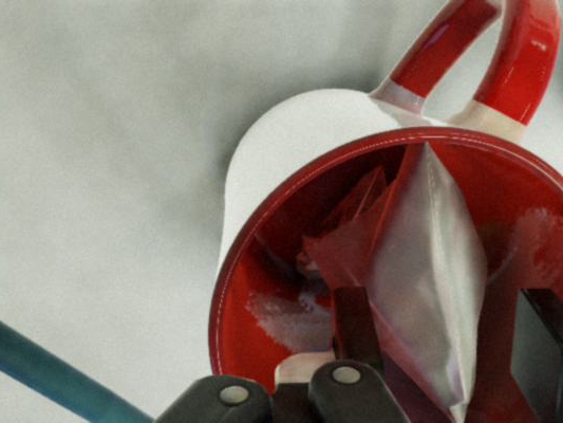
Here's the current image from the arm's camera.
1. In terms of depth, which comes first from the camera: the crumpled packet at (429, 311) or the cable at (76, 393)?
The cable.
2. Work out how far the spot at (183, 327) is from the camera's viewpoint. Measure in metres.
Around 0.281 metres.
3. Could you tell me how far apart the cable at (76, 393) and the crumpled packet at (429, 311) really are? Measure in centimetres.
Around 8.7 centimetres.
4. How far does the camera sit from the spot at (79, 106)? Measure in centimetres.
Around 25.2 centimetres.
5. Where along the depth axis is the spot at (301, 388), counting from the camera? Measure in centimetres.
Around 12.9 centimetres.
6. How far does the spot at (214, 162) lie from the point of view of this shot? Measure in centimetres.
Around 26.3 centimetres.
